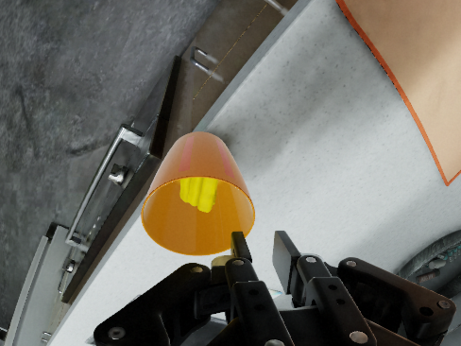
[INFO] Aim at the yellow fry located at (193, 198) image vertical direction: Up
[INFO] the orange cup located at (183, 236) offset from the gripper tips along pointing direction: 6cm
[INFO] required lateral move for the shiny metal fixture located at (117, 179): Left
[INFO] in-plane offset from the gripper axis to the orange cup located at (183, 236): Left by 5cm and down by 2cm
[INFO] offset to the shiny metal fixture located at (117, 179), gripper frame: Left by 19cm, down by 3cm and forward by 34cm
